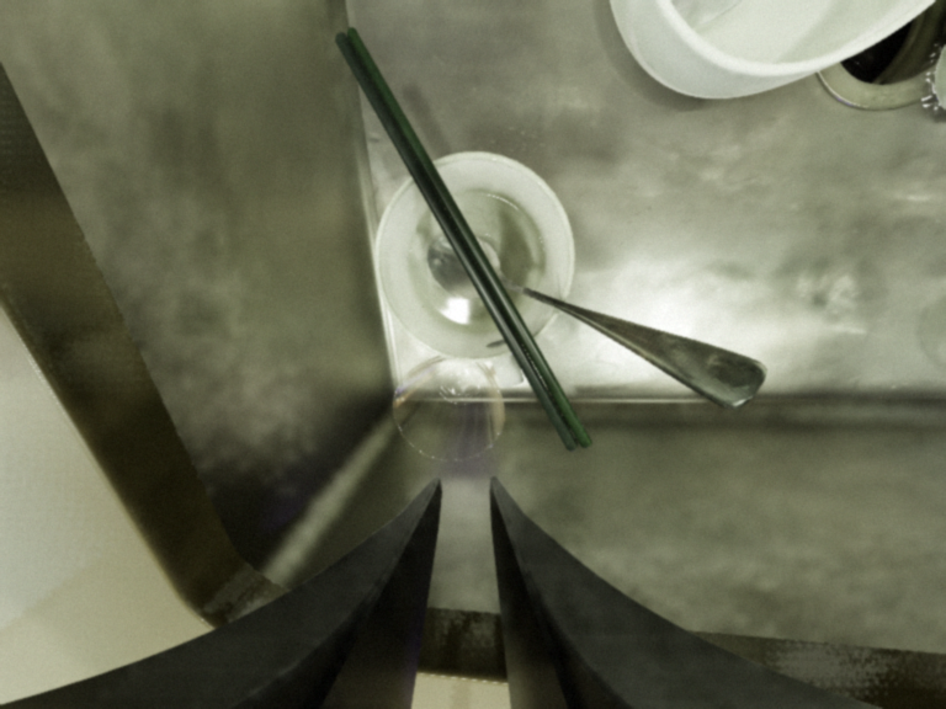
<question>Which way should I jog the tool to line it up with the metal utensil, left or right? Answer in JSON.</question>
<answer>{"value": "right"}</answer>
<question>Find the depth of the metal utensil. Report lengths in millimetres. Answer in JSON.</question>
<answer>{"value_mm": 108}</answer>
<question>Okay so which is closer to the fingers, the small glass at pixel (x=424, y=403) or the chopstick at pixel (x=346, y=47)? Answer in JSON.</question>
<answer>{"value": "small glass"}</answer>
